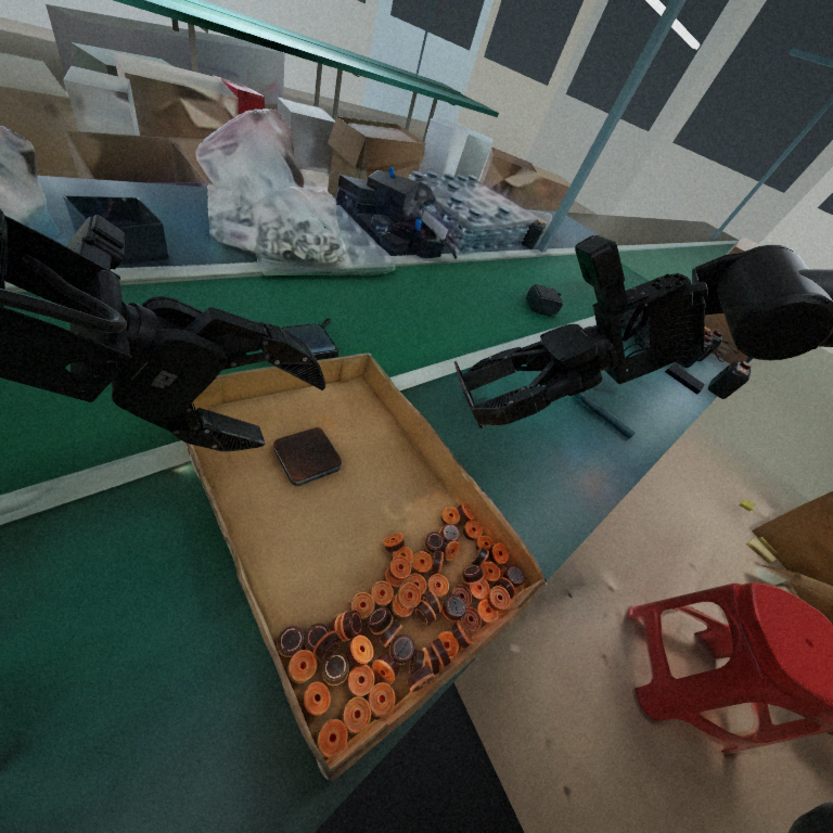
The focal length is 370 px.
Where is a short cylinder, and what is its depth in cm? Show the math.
Location: (446, 532)
Edges: (431, 552), (465, 504)
Apparent size = sqrt((465 - 431)^2 + (552 - 504)^2) = 59 px
Actual size ≈ 8.5 cm
Distance = focal length * actual size / apparent size = 370 * 8.5 / 59 = 53.3 cm
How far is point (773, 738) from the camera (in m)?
1.068
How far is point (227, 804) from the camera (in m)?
0.302
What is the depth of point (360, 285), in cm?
93.0
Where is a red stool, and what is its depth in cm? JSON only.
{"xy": [790, 670], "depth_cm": 88.9}
